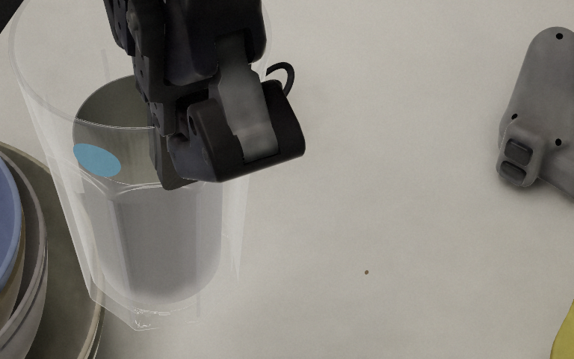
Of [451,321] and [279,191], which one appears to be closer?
[451,321]

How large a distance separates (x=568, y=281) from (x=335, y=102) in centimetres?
18.5

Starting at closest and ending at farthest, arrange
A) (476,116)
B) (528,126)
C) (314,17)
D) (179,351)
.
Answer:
(179,351)
(528,126)
(476,116)
(314,17)

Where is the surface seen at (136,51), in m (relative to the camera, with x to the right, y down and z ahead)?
(-0.045, -0.039, 0.379)

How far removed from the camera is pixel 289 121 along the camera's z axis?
349mm

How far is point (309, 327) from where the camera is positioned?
0.686 metres

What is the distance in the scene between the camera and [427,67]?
80.7cm

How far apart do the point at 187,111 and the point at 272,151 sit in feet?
0.086

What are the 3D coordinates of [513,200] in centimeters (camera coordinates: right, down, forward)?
(13.3, 1.2, 74.1)

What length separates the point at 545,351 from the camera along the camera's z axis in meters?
0.678

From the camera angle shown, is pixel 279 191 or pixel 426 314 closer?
pixel 426 314

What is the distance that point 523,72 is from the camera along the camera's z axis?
755 millimetres

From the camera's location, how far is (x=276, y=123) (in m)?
0.349

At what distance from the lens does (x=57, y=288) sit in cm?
67.6

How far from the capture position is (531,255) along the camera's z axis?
0.717 metres

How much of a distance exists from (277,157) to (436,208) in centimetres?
39.9

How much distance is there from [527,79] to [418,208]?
10.2 cm
